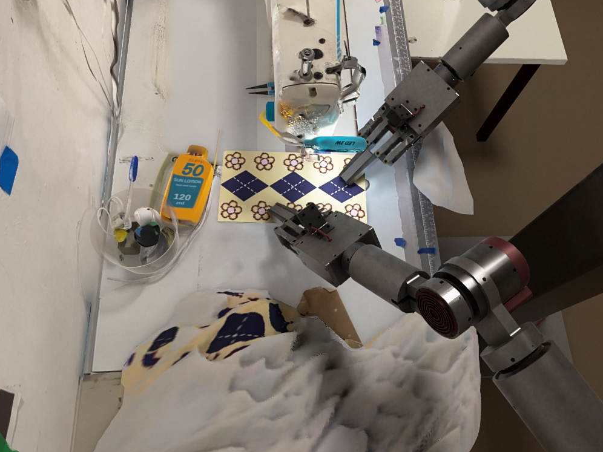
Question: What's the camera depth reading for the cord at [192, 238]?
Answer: 30.8 inches.

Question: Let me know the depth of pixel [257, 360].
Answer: I'd say 27.1 inches.

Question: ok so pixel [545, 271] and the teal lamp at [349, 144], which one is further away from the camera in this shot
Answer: That would be pixel [545, 271].

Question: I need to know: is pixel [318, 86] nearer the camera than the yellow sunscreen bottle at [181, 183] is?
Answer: Yes

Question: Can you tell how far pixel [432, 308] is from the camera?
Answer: Roughly 20.0 inches from the viewpoint.

